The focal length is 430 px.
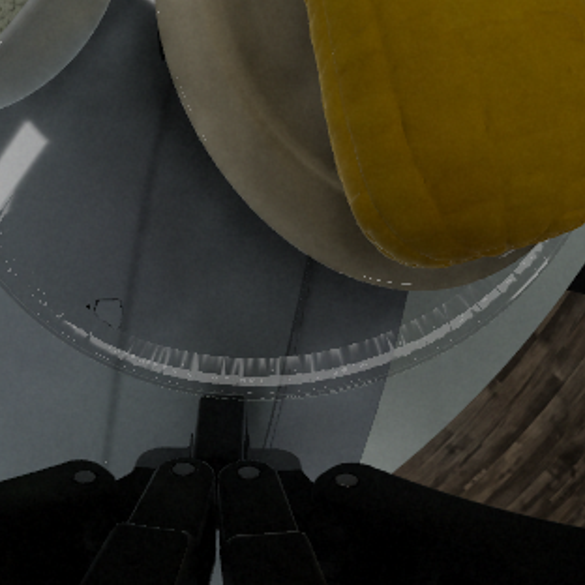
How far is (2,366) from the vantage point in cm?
13.1

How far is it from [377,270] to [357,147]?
0.125 feet

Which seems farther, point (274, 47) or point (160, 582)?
point (274, 47)

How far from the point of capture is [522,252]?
93mm

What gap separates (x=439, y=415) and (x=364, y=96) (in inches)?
15.44

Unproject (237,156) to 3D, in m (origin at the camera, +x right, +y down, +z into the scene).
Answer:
(-0.012, -0.030, 0.093)

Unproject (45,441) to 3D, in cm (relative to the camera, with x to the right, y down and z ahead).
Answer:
(-8.5, 5.9, 13.4)

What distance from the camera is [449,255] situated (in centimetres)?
6.3

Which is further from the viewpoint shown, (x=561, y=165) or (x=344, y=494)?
(x=344, y=494)

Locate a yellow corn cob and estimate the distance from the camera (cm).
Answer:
[531,149], 4.7 cm

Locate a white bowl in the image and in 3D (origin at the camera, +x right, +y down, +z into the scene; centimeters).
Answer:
[15, 60], at (-5.6, -4.4, 6.5)

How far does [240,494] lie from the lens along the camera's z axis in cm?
7.4

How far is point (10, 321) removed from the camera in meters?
0.128

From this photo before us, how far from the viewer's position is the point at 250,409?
0.127m

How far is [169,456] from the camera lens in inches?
3.62

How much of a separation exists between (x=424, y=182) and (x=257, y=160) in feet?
0.158

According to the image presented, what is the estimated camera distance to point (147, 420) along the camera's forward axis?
0.130 m

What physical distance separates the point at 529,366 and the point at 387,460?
3.158 ft
